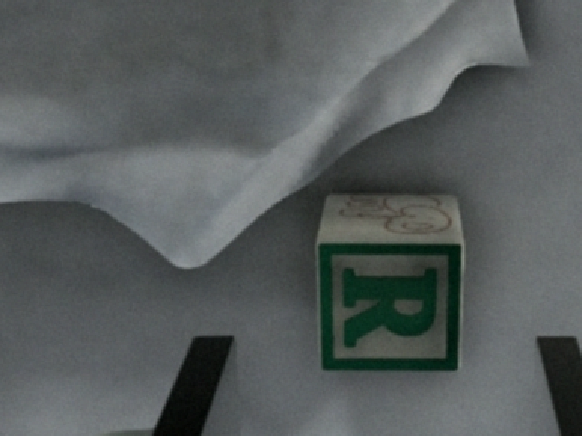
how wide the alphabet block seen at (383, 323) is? I'd estimate 3.0 centimeters.
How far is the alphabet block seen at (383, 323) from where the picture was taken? The camera is 20.3 centimeters from the alphabet block seen at (383, 323).
